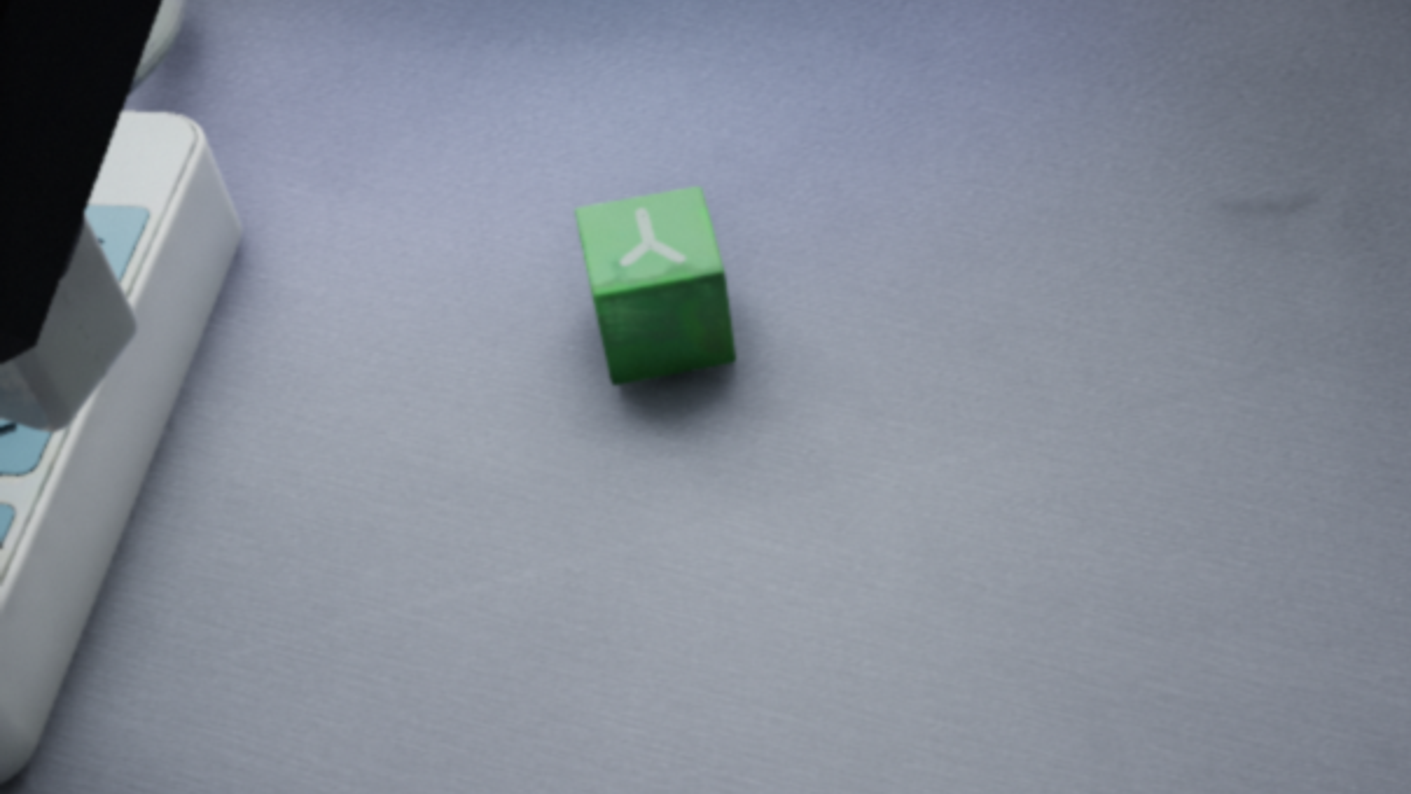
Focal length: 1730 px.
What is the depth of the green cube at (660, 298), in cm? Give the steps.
Physical size ≈ 4.0 cm
Edge pixels: (640, 196), (675, 373)
Apparent size = √((675 − 640)² + (373 − 196)²) = 180 px
Depth = focal length × physical size ÷ apparent size = 1730 × 4.0 ÷ 180 = 38.4 cm
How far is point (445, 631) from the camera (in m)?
0.357
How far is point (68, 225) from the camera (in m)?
0.188
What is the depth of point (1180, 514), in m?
0.372
